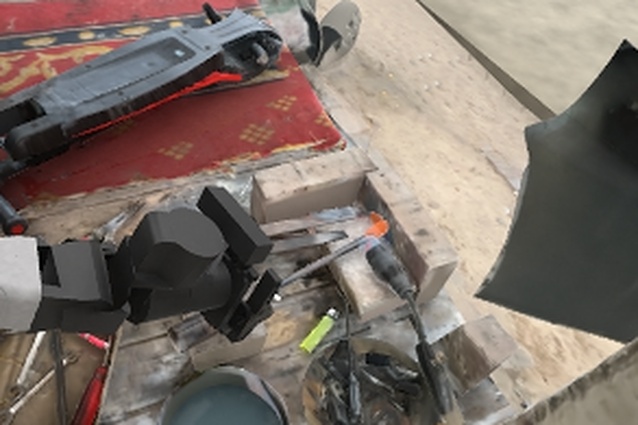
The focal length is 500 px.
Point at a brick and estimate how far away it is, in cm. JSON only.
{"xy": [425, 271], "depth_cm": 71.3}
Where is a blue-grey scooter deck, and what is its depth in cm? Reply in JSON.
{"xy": [62, 125], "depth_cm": 80.4}
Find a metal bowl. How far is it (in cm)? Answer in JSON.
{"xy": [425, 417], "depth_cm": 64.9}
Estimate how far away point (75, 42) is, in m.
1.084
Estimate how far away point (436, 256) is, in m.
0.711
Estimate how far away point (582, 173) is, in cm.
70.9
